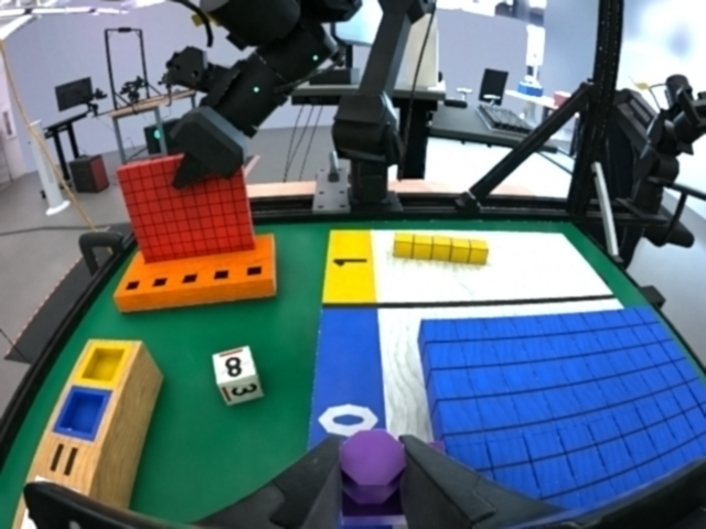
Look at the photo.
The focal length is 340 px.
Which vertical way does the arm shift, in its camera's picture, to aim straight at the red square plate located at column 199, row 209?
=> up
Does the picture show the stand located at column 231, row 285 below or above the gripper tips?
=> above
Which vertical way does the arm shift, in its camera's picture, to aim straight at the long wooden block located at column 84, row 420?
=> down
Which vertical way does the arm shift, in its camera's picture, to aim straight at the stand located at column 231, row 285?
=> up
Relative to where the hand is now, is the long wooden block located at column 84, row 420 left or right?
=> left
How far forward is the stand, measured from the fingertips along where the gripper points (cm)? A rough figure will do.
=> 24
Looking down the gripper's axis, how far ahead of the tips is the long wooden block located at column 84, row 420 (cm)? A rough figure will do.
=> 8
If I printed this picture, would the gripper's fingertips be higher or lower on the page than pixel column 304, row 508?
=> higher
